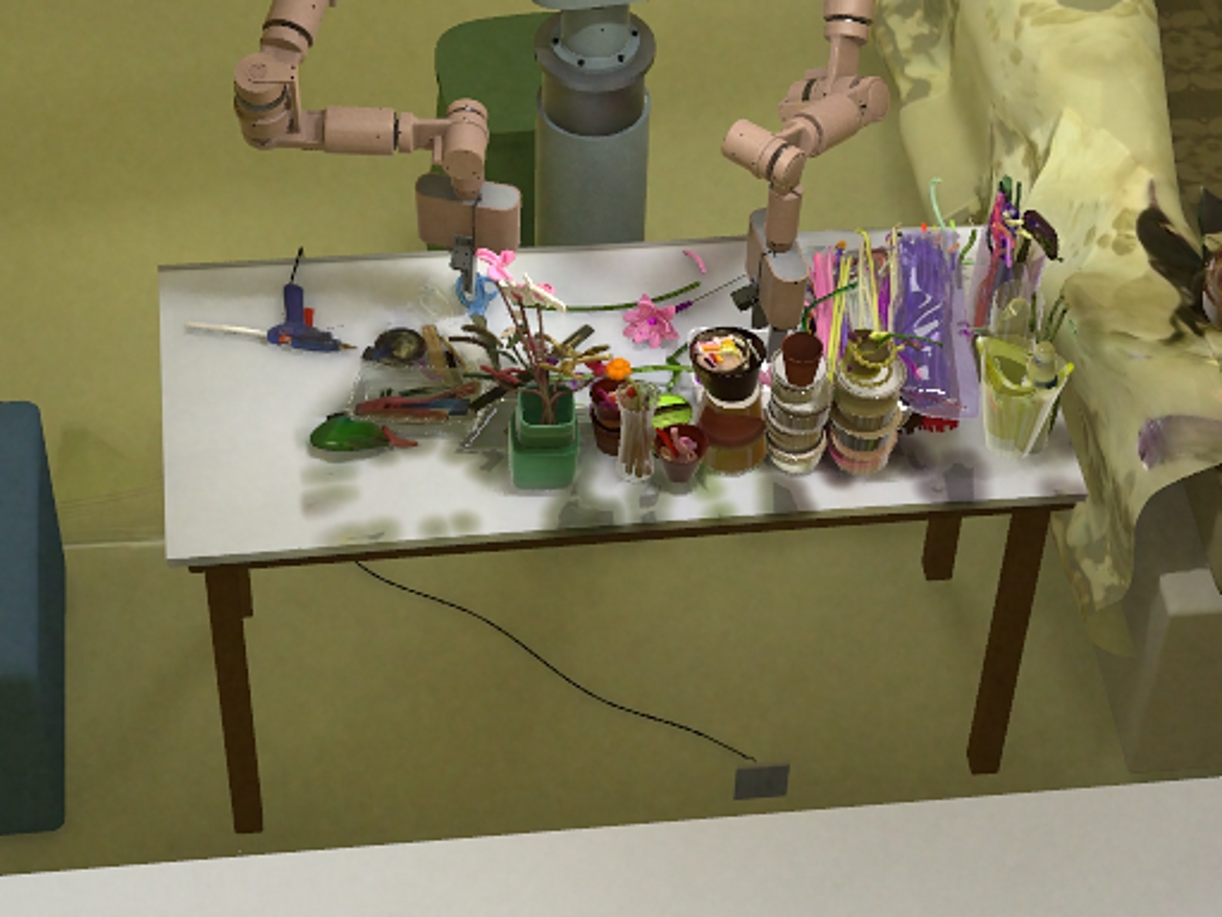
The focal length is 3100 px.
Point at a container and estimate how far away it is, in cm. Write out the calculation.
Pixel: (1032, 402)
Edge pixels: (981, 379), (1068, 372)
Size in the image = sqrt((1068 - 981)**2 + (379 - 372)**2) = 87 px
True size ~ 12.4 cm
Distance from the camera = focal length * true size / size in the image = 3100 * 12.4 / 87 = 441.8 cm
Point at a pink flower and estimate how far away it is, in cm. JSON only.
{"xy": [645, 330], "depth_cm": 455.5}
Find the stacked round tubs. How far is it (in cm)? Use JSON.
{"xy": [886, 414], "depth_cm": 431.1}
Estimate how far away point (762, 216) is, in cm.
435.2
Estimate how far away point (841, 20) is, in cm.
445.1
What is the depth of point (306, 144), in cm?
425.4
